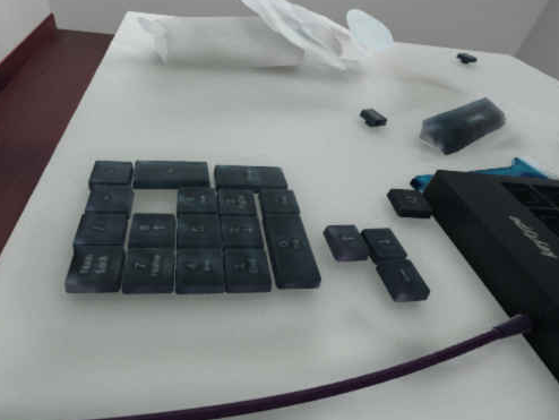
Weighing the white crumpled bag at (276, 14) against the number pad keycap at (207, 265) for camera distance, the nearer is the number pad keycap.
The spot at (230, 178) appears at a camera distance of 6 in.
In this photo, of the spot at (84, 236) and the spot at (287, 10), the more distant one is the spot at (287, 10).
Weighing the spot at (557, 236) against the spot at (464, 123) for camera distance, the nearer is the spot at (557, 236).
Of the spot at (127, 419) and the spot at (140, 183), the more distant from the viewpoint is the spot at (140, 183).
